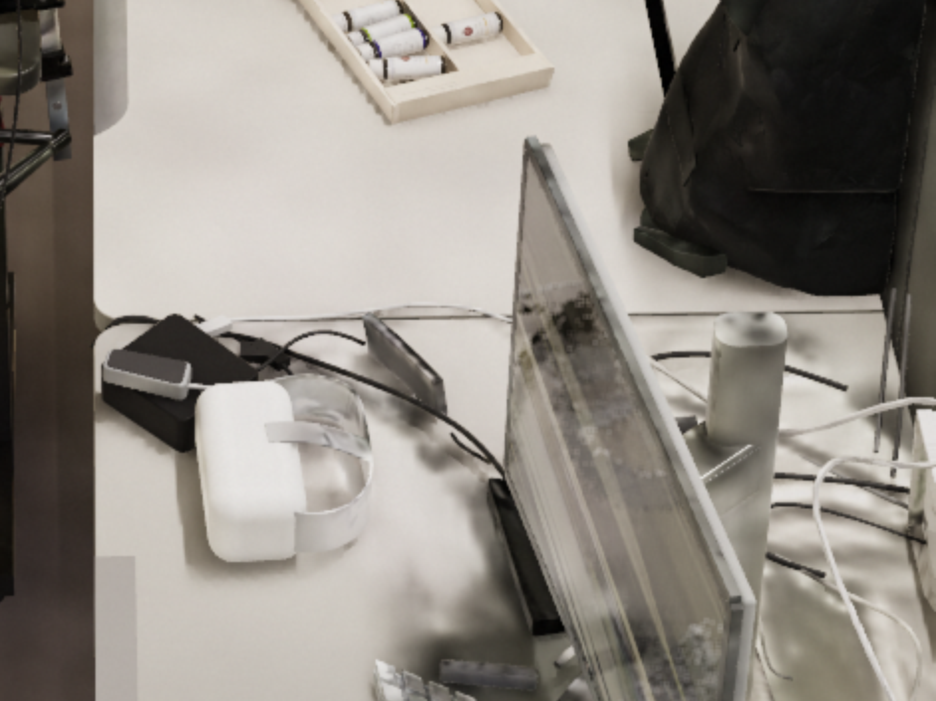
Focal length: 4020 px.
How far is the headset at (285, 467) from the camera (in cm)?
369.5
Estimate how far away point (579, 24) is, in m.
4.280
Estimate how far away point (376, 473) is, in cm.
368.5
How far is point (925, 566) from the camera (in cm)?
359.2
